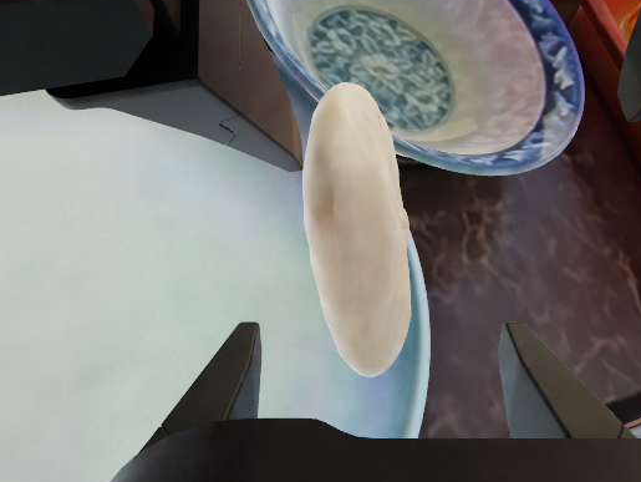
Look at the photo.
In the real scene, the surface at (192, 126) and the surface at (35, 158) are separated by 14 cm, point to point.
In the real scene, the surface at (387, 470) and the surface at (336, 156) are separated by 16 cm, point to point.
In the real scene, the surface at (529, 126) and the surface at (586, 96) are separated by 13 cm, point to point.
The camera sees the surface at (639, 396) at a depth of 33 cm.
